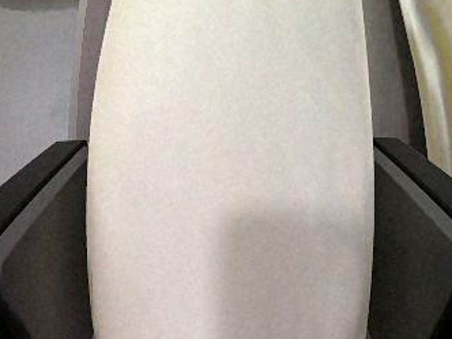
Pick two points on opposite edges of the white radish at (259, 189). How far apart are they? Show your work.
Actual size ≈ 3.6 cm
Edges: (87, 189), (374, 189)
Size in the image = 374 - 87 = 287 px
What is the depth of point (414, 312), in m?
0.040
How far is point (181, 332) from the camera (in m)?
0.034
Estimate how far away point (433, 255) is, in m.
0.036
